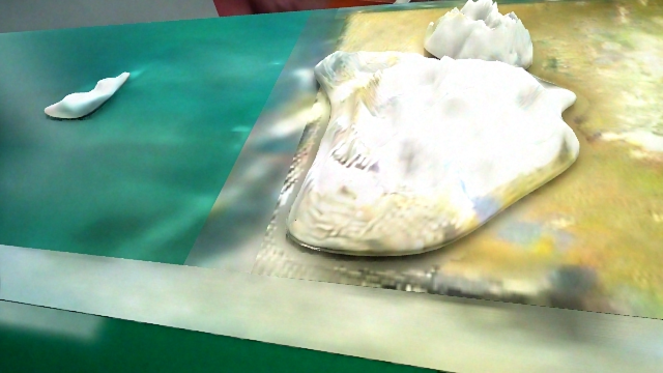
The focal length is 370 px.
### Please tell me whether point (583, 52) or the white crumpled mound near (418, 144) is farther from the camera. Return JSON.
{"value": "point (583, 52)"}

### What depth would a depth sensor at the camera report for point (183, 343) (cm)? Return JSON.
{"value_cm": 20.7}

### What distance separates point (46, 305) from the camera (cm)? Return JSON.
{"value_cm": 23.7}

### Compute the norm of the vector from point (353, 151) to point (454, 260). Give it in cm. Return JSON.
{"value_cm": 9.5}

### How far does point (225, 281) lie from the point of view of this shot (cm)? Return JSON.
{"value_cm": 22.8}

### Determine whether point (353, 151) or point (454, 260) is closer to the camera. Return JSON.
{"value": "point (454, 260)"}

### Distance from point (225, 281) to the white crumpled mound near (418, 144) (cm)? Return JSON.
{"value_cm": 15.2}

